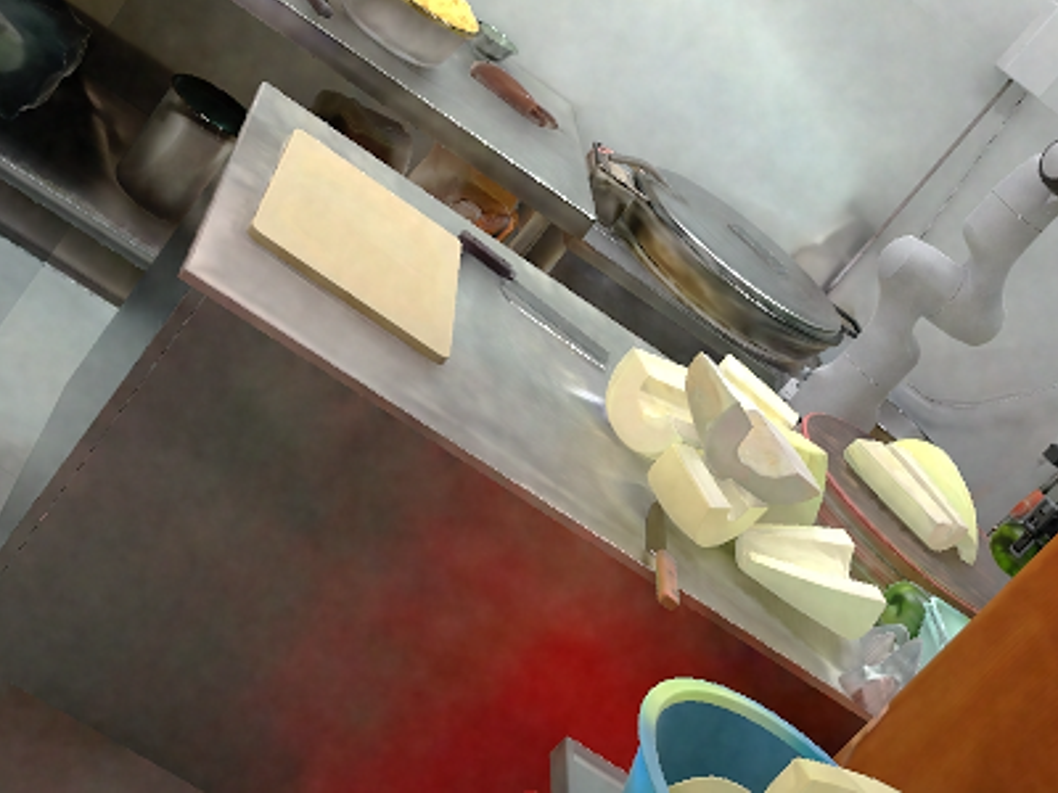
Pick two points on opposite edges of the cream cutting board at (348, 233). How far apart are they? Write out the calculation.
Real size ≈ 31.3 cm
Edge pixels: (270, 180), (454, 305)
Apparent size = sqrt((454 - 270)^2 + (305 - 180)^2) = 222 px
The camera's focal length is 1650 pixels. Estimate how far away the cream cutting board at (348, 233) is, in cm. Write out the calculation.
Depth = focal length * real size / apparent size = 1650 * 31.3 / 222 = 232.6 cm
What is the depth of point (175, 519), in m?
2.076
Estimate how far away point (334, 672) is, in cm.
216.4
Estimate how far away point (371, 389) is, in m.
1.984
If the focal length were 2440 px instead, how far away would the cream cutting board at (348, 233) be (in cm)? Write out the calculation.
Depth = focal length * real size / apparent size = 2440 * 31.3 / 222 = 344.0 cm
